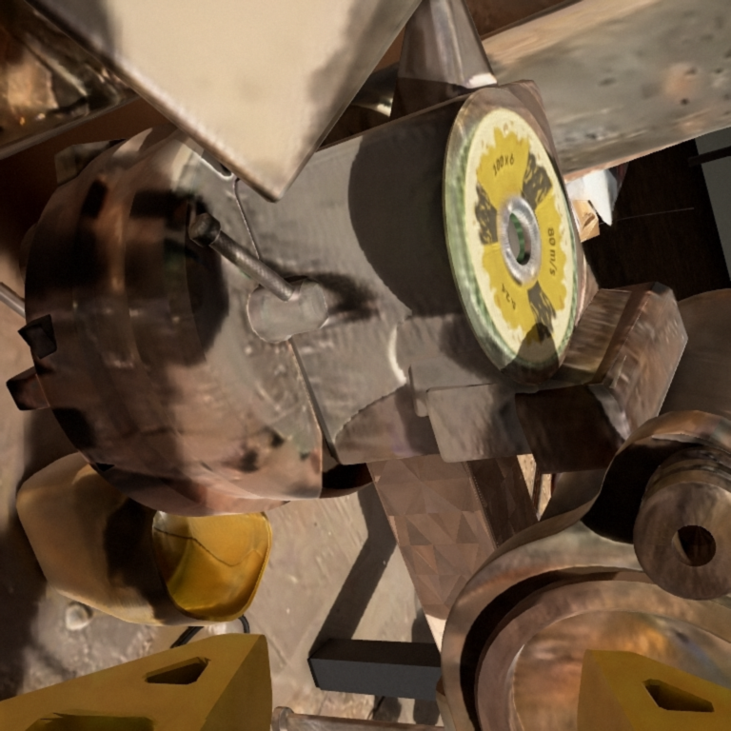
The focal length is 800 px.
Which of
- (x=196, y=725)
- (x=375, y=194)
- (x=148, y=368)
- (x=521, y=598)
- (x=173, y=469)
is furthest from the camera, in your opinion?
(x=173, y=469)

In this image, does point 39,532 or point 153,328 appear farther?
point 39,532

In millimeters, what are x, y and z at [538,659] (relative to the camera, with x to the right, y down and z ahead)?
(46, 78, 213)

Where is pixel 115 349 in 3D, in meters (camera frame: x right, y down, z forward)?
(-0.088, -0.006, 0.282)

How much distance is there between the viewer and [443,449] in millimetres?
265

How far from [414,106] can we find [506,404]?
4.11 inches

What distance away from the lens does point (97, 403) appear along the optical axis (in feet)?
0.945

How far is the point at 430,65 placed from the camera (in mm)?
257

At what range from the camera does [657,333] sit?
0.909ft

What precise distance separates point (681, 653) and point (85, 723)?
16.2 centimetres

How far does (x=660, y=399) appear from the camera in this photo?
0.864 feet

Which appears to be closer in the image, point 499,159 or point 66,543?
point 499,159

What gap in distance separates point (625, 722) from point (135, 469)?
10.11 inches

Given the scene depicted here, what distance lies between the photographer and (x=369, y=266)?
0.855ft

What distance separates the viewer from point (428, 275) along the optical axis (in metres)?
0.252

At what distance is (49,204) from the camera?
0.308m

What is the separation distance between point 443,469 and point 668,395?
8.4cm
